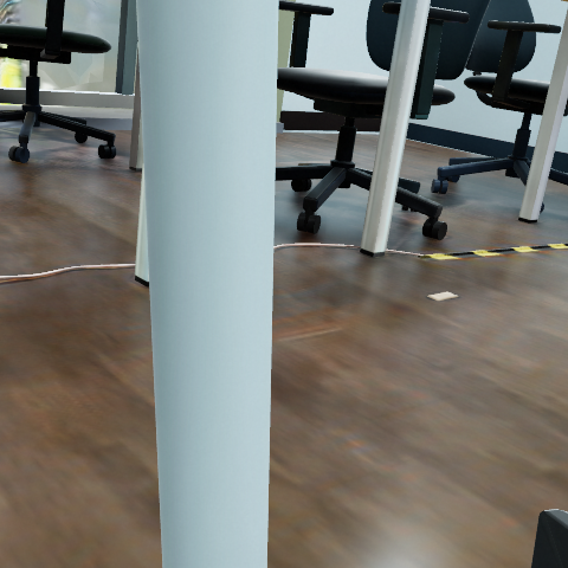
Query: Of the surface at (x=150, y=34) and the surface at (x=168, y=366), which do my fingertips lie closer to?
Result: surface at (x=168, y=366)
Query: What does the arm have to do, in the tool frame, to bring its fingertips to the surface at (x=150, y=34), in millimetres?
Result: left 8; up 71; forward 7
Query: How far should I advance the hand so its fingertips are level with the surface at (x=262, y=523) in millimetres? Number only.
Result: 8
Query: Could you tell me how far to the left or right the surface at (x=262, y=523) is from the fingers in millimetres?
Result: right 7
